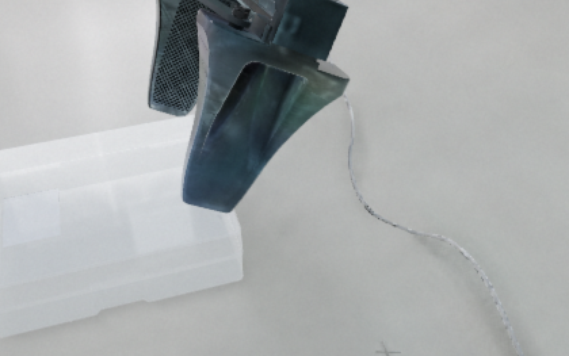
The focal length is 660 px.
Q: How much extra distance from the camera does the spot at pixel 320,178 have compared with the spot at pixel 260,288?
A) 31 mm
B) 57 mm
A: B) 57 mm
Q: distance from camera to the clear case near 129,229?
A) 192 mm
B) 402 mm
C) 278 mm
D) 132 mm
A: C) 278 mm
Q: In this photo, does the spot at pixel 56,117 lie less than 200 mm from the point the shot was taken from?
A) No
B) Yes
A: A) No
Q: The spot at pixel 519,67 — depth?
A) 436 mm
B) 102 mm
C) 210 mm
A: A) 436 mm
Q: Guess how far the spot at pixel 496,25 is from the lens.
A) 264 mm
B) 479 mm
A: B) 479 mm
